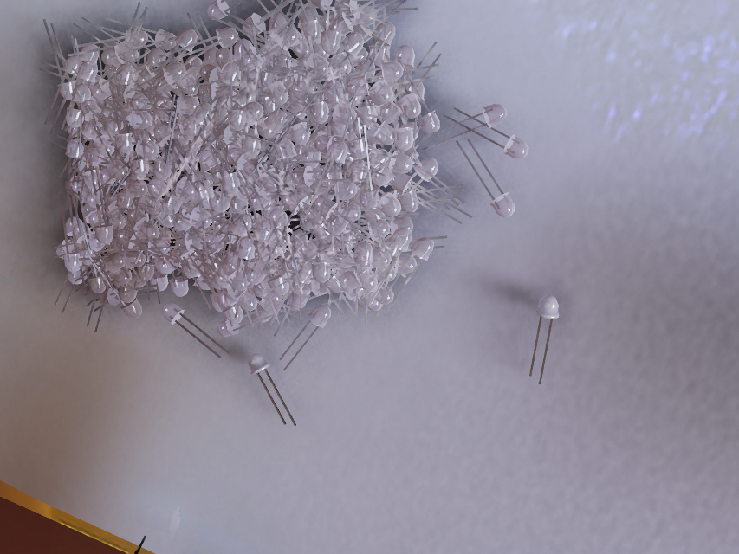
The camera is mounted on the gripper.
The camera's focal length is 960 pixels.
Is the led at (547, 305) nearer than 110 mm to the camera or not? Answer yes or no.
no
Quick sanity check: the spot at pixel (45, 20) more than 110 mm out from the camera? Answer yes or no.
yes
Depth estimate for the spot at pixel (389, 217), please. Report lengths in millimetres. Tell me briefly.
Depth: 235 mm.
